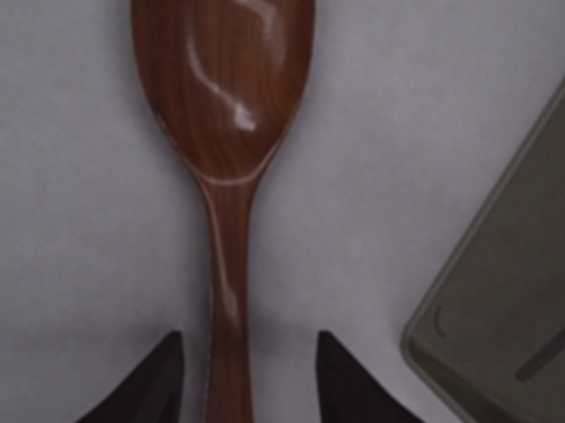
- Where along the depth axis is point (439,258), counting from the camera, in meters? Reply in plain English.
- I'd say 0.132 m.
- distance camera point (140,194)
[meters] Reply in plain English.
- Somewhere near 0.103 m.
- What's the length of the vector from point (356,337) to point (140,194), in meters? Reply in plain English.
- They're about 0.082 m apart.
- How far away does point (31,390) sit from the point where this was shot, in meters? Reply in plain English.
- Maybe 0.104 m.
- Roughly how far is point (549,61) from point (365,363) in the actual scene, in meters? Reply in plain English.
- Looks like 0.113 m.
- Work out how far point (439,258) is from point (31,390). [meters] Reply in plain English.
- I get 0.129 m.
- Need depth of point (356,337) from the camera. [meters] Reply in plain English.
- The camera is 0.130 m from point (356,337).
